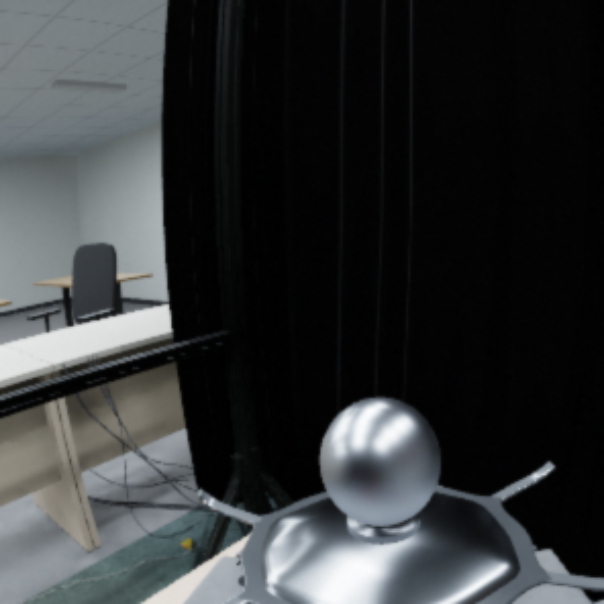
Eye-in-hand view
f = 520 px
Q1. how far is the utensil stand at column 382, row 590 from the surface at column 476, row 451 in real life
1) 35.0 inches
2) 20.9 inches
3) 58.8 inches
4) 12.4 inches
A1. 3

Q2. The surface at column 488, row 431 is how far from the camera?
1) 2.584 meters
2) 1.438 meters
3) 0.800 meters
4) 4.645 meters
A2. 2

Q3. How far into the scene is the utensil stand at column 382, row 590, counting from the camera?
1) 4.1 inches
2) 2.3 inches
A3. 1

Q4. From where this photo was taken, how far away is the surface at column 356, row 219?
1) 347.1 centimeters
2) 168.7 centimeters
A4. 2

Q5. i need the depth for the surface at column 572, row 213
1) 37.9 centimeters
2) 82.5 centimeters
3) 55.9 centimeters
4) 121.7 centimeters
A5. 4

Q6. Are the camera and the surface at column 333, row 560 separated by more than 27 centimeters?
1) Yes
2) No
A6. 2

